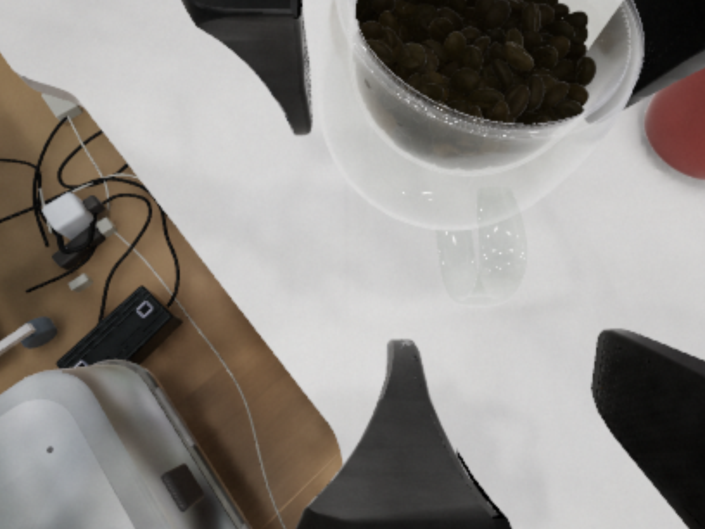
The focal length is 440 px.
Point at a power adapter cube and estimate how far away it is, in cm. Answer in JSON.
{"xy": [73, 213], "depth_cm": 99.1}
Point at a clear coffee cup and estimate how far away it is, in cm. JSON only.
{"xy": [489, 192], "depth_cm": 12.1}
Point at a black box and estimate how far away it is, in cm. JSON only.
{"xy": [125, 337], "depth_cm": 90.6}
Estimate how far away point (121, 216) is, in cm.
109.1
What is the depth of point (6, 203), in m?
1.086
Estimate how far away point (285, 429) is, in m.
0.926
